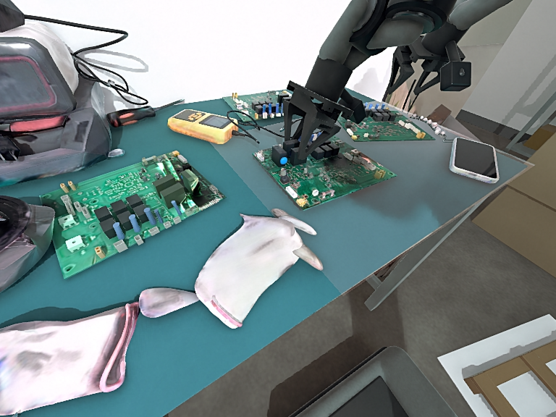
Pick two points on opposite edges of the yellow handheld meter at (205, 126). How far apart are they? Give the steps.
Actual size ~ 16.5 cm
Opposite edges: (168, 118), (244, 135)
Size in the image = sqrt((244 - 168)**2 + (135 - 118)**2) = 78 px
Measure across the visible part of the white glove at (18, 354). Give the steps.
Actual size ~ 7.1 cm
Opposite edges: (10, 325), (33, 409)
Size in the image = sqrt((33 - 10)**2 + (409 - 325)**2) = 87 px
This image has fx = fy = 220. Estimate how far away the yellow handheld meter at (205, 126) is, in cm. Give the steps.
Depth = focal length * actual size / size in the image = 220 * 16.5 / 78 = 46.5 cm
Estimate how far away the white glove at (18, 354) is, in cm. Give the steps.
Depth = focal length * actual size / size in the image = 220 * 7.1 / 87 = 18.0 cm
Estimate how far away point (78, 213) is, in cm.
29.6
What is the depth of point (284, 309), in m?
0.225
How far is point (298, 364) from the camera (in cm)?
80.8
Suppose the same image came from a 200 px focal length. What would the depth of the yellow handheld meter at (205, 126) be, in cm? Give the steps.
Depth = focal length * actual size / size in the image = 200 * 16.5 / 78 = 42.3 cm
